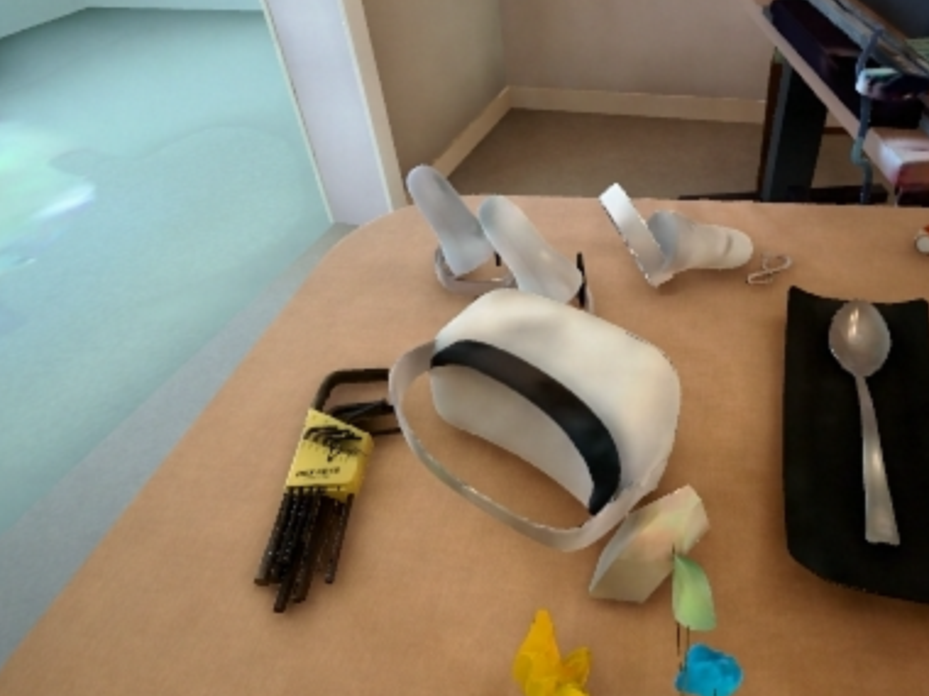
I'd like to know the distance between the white controller at (502,233) and the white vr headset at (541,374). [cm] No need to be exact.
Answer: Looks like 15cm.
Give your best guess for how wide the white vr headset is. [cm] No need to be exact.
Answer: About 18cm, judging by the image.
Please tell me the depth of the silver spoon as seen from the camera. [cm] No need to be exact.
Answer: Approximately 50cm.
